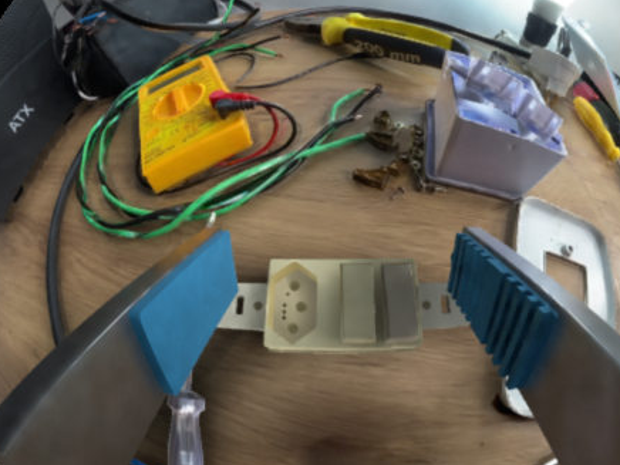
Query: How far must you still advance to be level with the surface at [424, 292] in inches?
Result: 0.7 inches
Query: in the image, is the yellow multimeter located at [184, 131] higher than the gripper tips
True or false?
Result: true
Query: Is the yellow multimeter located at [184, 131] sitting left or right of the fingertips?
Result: left
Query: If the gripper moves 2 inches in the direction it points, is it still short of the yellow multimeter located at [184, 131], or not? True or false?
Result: true
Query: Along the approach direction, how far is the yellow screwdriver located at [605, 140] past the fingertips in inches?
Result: 4.9 inches
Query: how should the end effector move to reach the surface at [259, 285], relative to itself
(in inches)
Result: 1.3 inches to the left; 0.8 inches down; 0.7 inches forward
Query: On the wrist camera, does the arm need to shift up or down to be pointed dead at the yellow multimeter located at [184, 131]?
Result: up
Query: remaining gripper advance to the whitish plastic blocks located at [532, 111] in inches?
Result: 1.5 inches
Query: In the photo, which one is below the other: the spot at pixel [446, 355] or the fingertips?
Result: the spot at pixel [446, 355]
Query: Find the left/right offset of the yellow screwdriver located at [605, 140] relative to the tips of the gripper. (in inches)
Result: 10.6 inches to the right
